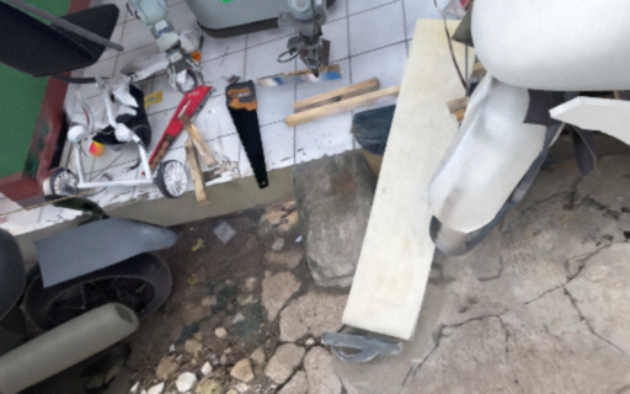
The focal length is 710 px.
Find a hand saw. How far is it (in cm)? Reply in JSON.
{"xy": [252, 138], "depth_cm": 236.1}
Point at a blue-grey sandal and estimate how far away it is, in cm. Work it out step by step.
Pixel: (362, 344)
Opposite edges: (359, 361), (362, 336)
Size in the image = √((362 - 359)² + (361 - 336)²) = 25 px
True size ≈ 6.8 cm
Distance = focal length × true size / size in the image = 710 × 6.8 / 25 = 193.1 cm
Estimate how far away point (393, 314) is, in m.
1.95
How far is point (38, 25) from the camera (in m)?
2.01
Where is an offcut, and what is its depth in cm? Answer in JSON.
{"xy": [204, 154], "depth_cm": 237.3}
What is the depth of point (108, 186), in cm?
242.9
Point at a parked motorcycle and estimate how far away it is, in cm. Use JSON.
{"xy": [110, 255], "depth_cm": 193.9}
